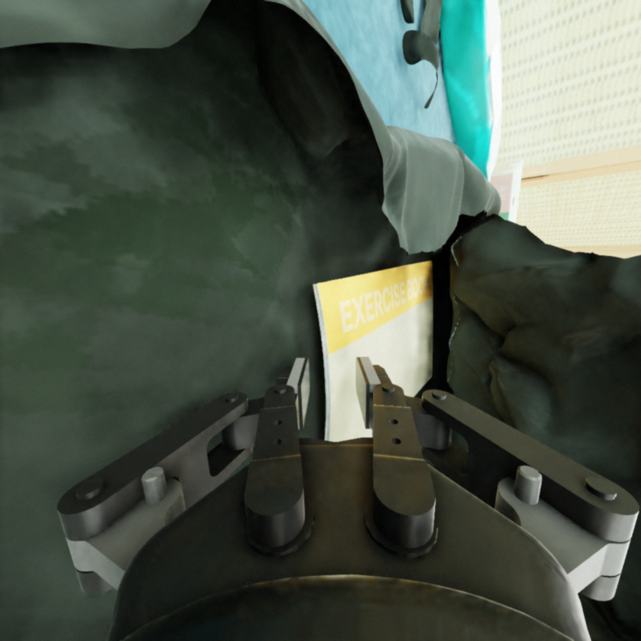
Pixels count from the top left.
How far back from the lens is the spot at pixel (581, 603)? Tell me briefly. Depth: 16.7 centimeters.
Depth estimate for the spot at pixel (263, 313), please. Tell me briefly. About 13.7 centimeters from the camera.
does the camera sit more than 12 centimeters from the spot at pixel (208, 504)
Answer yes or no. no
Checking: how far is the spot at pixel (584, 11) from my camera right now? Tell me briefly. The camera is 57.2 centimeters from the spot at pixel (584, 11).
Quick one: depth of the spot at pixel (357, 178)? Tell me briefly. Roughly 18.6 centimeters.
Please estimate how far the spot at pixel (87, 284) lies from the spot at pixel (357, 178). Tell me briefly. About 16.5 centimeters.
the spot at pixel (87, 284) further than 20 centimeters from cam
Answer yes or no. no
